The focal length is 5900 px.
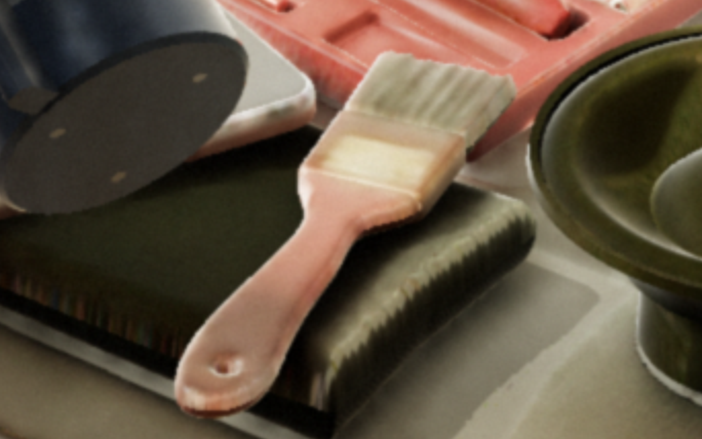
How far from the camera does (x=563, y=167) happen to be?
1714 millimetres

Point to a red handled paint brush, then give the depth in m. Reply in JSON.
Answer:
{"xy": [384, 122], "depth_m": 1.783}

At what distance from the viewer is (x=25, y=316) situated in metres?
1.753

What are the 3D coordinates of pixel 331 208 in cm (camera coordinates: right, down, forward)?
(-0.6, -0.3, 174.2)

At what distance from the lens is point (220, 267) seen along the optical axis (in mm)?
1736

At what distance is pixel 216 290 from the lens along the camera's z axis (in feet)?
5.664

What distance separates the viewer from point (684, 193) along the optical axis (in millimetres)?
1726

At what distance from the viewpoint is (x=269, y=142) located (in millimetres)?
1791

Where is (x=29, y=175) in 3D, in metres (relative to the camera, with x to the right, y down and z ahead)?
(-0.082, -0.011, 1.513)

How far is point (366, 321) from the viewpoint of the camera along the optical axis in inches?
67.33

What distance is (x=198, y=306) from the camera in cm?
171.9

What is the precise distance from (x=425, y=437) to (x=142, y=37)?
26.7 cm
